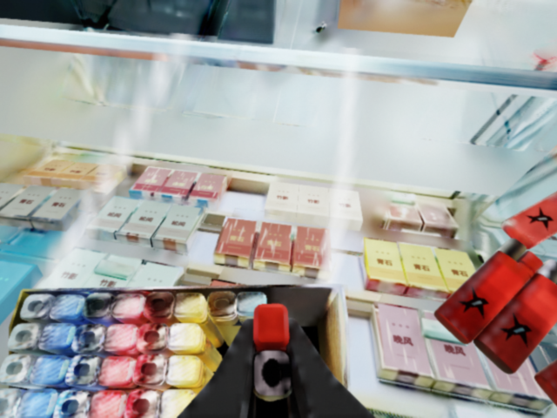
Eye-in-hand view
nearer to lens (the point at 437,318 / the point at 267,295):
the point at 267,295
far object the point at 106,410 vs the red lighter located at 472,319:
the red lighter located at 472,319
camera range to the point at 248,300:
12.5 cm
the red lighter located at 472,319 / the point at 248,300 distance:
14.7 cm
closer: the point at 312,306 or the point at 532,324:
the point at 312,306
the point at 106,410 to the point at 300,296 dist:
8.1 cm
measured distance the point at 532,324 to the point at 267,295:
16.5 cm
